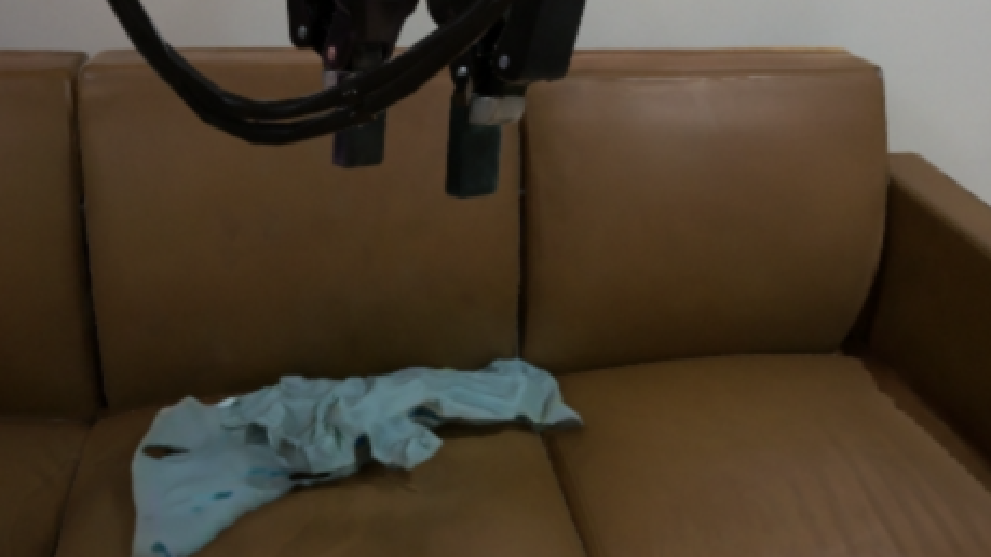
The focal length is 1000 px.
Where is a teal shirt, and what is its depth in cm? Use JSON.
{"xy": [182, 519], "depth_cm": 109.7}
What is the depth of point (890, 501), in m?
1.204
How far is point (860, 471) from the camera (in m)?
1.247
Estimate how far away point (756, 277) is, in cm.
150.7
